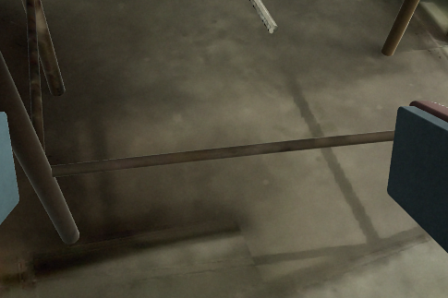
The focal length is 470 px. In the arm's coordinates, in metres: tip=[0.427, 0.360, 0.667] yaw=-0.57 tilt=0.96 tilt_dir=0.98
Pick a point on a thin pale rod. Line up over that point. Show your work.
Thin pale rod: at (262, 15)
Where the gripper would land: below the image
Offset right in the image ≈ 0.032 m
Offset up in the image ≈ 0.105 m
Image right, in the arm's axes = (cos(yaw), sin(yaw)) = (cos(-0.57), sin(-0.57)) = (0.842, -0.540)
Image up, in the arm's axes = (-sin(yaw), cos(yaw)) = (0.540, 0.842)
Move = offset right * image right + offset up * image up = 0.032 * (0.842, -0.540) + 0.105 * (0.540, 0.842) = (0.084, 0.071) m
New position = tip + move = (0.427, 0.360) + (0.084, 0.071) = (0.511, 0.431) m
Length of the move = sqrt(0.084^2 + 0.071^2) = 0.110 m
Lined up before the move (within 0.02 m)? 0.110 >= 0.02, so no
